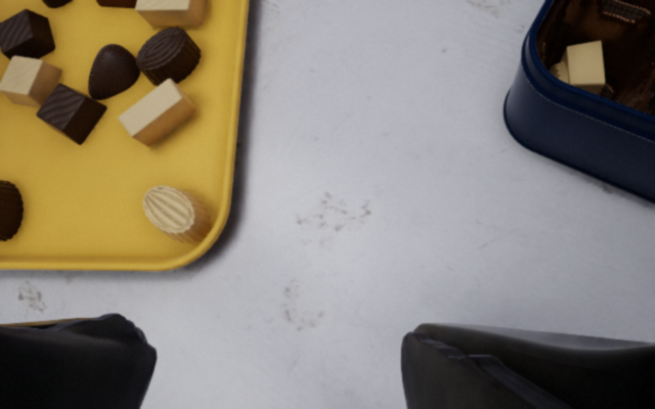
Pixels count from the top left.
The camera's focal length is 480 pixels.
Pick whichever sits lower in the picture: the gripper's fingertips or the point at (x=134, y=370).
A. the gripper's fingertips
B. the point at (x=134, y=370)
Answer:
B
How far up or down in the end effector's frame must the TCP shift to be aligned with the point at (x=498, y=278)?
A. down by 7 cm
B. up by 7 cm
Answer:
A
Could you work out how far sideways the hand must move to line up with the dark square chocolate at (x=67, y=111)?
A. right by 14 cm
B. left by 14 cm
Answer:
B
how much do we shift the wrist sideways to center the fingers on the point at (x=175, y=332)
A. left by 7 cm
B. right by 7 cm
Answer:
A
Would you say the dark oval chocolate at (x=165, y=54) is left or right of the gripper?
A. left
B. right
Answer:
A
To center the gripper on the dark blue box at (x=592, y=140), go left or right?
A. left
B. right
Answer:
B
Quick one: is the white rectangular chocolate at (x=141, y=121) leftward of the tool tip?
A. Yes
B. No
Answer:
A
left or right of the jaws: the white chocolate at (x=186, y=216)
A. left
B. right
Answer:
A
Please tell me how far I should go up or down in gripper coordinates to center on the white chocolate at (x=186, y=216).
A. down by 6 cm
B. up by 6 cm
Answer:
A
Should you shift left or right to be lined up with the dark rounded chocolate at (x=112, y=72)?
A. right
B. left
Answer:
B
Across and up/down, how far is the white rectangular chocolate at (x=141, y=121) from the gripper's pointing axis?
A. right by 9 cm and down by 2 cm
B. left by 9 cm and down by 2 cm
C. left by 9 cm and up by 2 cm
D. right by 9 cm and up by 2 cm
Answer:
B
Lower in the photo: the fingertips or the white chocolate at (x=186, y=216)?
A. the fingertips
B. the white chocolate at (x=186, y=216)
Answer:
A
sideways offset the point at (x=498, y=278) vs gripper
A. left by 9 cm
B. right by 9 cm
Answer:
B
